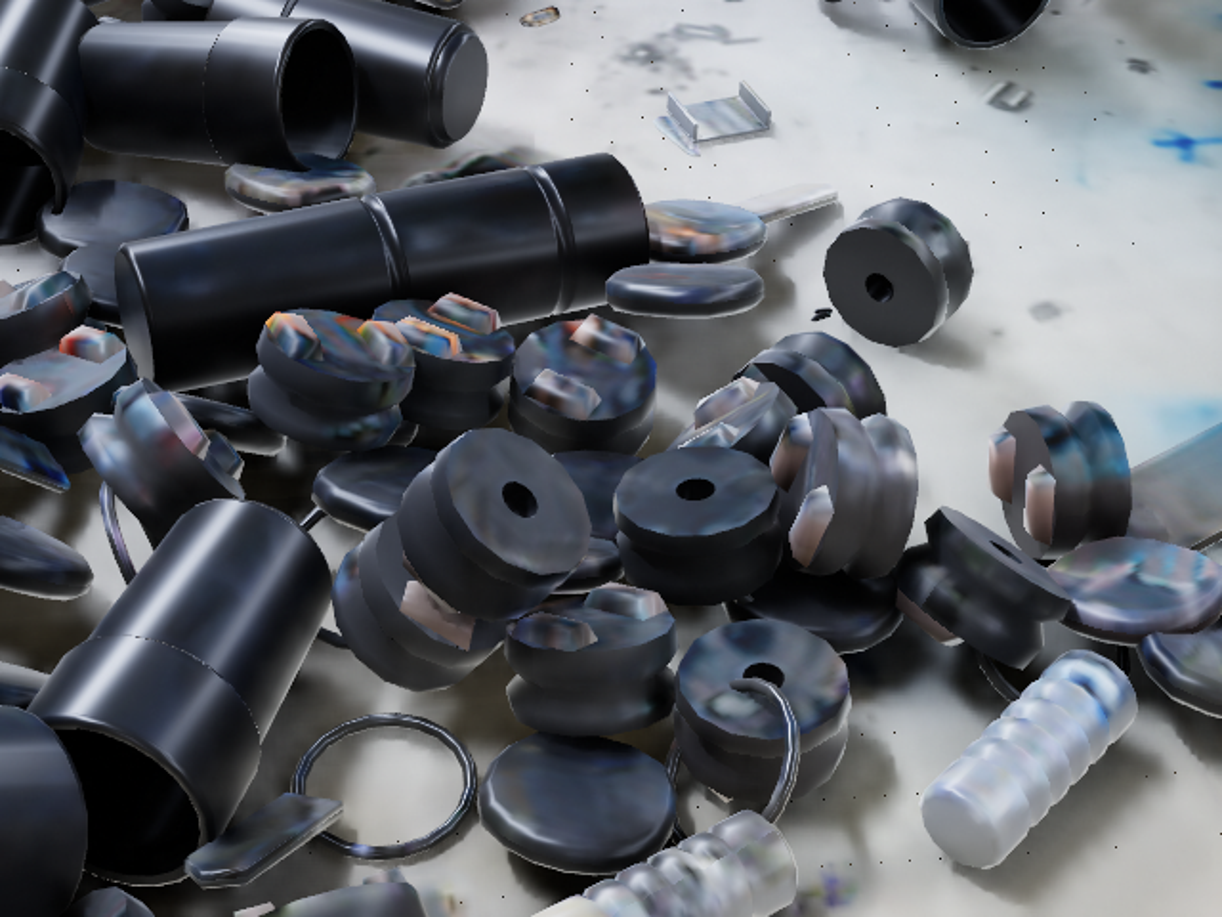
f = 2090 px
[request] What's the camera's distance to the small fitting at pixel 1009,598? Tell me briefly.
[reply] Roughly 25 cm from the viewpoint.
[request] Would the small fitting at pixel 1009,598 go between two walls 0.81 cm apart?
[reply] No.
